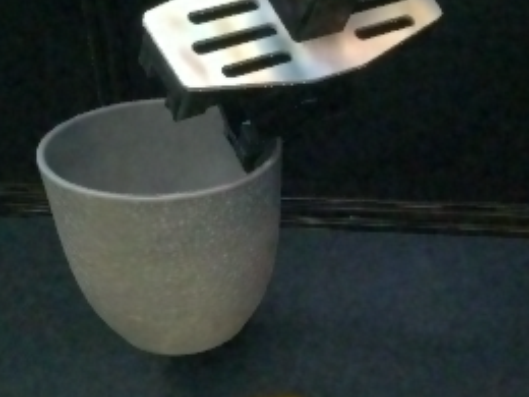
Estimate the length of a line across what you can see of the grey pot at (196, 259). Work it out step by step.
Actual span ≈ 14.7 cm
Opposite edges: (159, 99), (159, 354)
Apparent span = 354 − 99 = 255 px
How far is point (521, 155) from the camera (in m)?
0.704
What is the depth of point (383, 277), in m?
0.655
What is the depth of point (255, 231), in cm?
47.1
